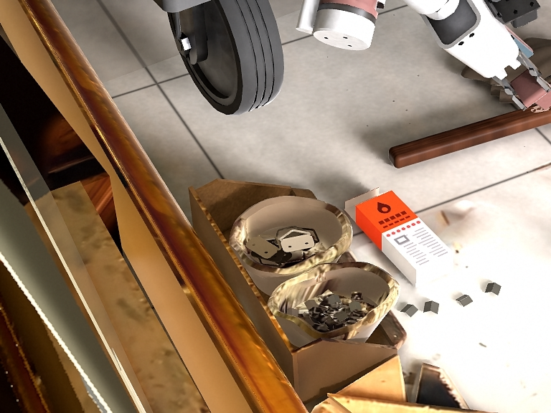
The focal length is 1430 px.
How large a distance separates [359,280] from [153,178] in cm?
22.4

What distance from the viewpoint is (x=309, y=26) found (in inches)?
42.86

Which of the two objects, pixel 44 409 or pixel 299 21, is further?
pixel 299 21

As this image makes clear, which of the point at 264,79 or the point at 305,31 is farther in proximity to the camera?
the point at 264,79

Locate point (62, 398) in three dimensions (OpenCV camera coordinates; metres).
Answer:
(-0.099, 0.089, 0.662)

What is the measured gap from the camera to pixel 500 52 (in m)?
1.225

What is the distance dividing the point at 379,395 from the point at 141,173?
316mm

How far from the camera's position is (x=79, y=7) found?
1.603 m

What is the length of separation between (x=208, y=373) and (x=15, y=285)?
16.43 inches

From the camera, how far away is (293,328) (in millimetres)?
1160

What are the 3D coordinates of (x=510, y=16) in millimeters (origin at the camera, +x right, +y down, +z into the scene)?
(205, -166, 1247)

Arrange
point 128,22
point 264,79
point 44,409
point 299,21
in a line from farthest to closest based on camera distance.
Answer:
1. point 128,22
2. point 264,79
3. point 299,21
4. point 44,409

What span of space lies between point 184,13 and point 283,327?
33.6 cm

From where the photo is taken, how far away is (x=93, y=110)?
1.369 m

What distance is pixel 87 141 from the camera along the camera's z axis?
1.340 meters

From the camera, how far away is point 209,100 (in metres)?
1.417

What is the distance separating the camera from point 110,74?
1505mm
